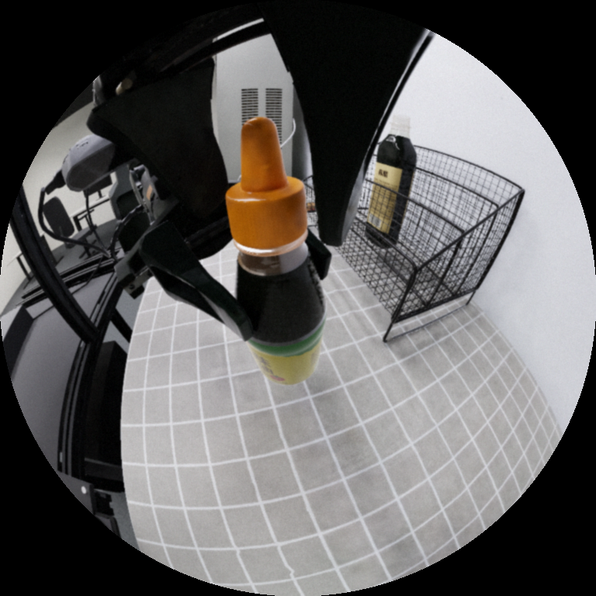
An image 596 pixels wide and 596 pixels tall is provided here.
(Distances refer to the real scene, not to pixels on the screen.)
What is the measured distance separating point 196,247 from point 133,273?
5.4 cm

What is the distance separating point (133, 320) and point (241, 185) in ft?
5.338

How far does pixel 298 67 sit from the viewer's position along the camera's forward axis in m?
0.016

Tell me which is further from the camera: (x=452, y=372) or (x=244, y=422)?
(x=452, y=372)

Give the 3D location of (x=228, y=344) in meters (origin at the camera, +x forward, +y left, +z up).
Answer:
(0.243, 0.087, -0.059)

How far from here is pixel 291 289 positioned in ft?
0.284

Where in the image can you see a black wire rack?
[411,278]

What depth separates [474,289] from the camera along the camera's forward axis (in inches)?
10.43

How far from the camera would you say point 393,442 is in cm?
15.6

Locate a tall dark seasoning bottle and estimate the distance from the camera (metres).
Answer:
(396, 177), 0.250 metres

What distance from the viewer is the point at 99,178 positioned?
0.060m

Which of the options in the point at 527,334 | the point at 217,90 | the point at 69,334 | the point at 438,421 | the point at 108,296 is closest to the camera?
the point at 438,421

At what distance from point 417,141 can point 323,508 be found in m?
0.631

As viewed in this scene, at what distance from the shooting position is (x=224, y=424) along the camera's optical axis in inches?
6.77

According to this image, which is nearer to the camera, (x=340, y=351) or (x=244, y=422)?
(x=244, y=422)

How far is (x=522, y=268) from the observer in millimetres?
191

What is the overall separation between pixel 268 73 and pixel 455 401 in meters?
1.160

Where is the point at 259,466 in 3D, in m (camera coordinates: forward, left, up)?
(0.144, 0.036, -0.155)

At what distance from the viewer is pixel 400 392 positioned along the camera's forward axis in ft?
0.643
